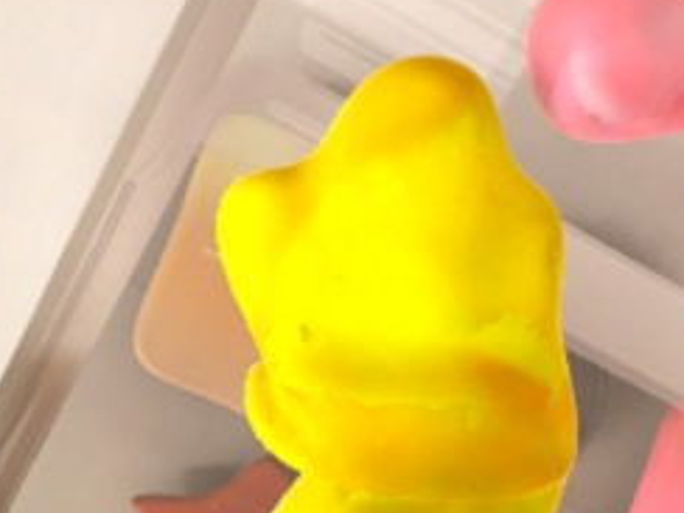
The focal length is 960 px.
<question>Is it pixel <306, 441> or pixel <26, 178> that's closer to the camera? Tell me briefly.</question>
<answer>The closer one is pixel <306, 441>.</answer>
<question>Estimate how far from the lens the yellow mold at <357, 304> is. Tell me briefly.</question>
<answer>11.1 centimeters or so.</answer>
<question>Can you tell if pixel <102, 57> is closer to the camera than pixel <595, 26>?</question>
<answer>Nope.</answer>
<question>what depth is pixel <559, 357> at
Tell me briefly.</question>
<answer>About 11.7 centimeters.</answer>
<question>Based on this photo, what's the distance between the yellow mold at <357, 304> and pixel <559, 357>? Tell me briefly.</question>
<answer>About 2.6 centimeters.</answer>
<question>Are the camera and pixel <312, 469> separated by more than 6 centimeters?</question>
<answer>Yep.</answer>
